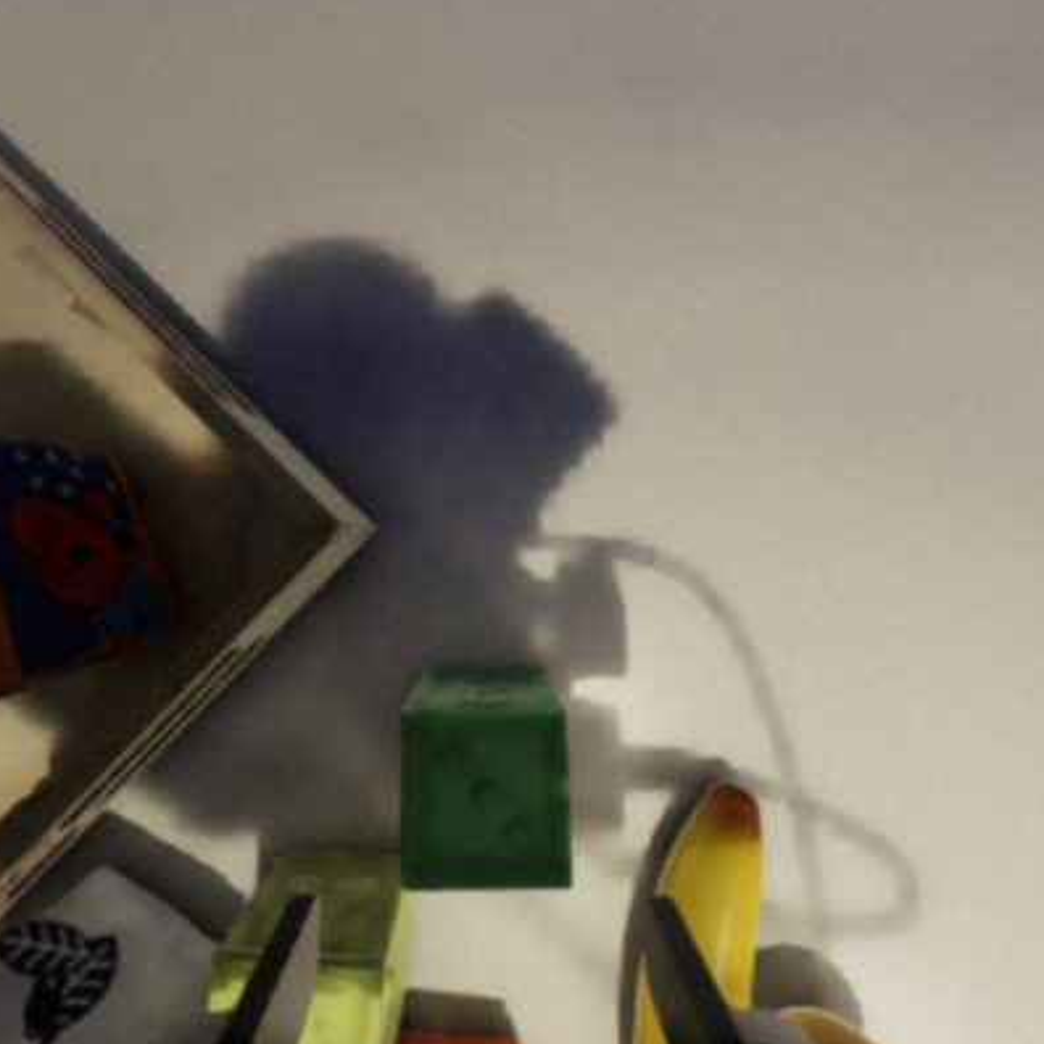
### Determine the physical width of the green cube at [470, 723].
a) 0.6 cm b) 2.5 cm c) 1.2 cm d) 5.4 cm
d

